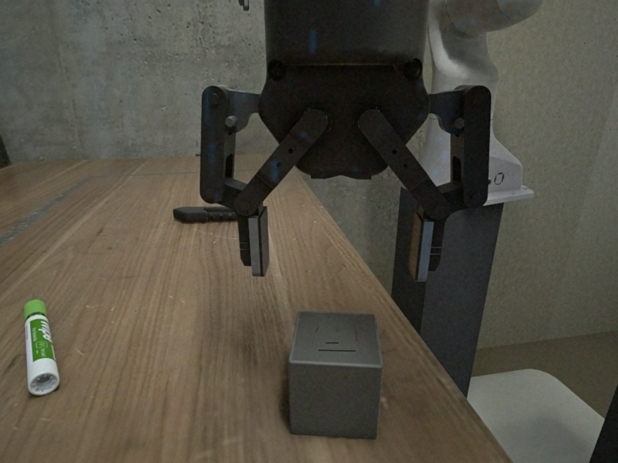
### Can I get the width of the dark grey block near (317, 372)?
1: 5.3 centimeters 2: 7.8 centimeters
1

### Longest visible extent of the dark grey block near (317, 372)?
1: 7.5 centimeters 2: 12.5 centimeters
1

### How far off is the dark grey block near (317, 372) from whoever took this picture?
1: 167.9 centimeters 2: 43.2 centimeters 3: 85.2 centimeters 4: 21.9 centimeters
4

